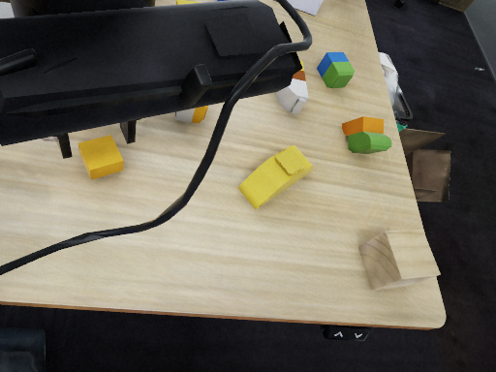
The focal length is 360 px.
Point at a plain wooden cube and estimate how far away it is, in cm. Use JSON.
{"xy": [407, 263], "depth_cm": 35.9}
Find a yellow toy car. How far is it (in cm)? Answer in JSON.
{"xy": [264, 175], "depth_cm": 38.1}
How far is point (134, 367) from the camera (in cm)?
102.6
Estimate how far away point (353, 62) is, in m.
0.58
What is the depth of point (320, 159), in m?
0.46
